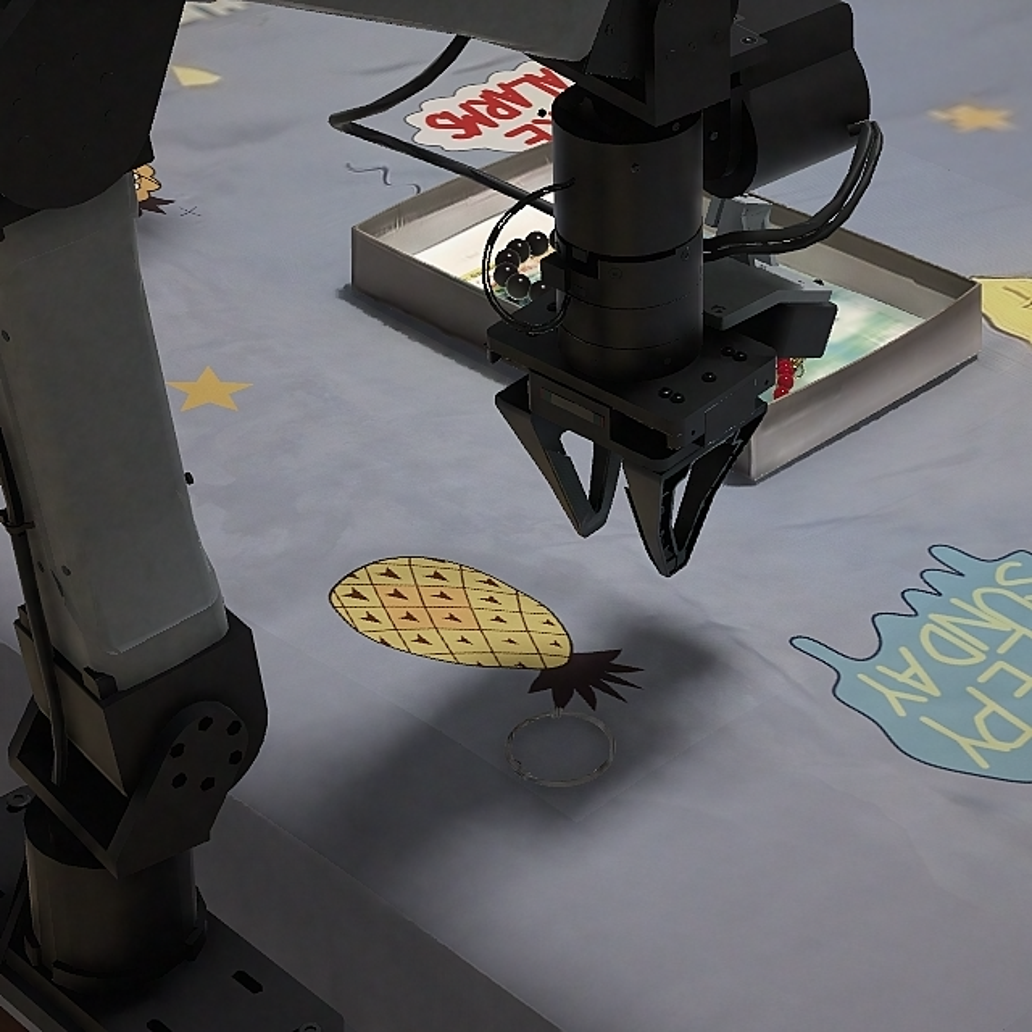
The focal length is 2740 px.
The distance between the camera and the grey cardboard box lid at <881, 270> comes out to 1.5 metres.
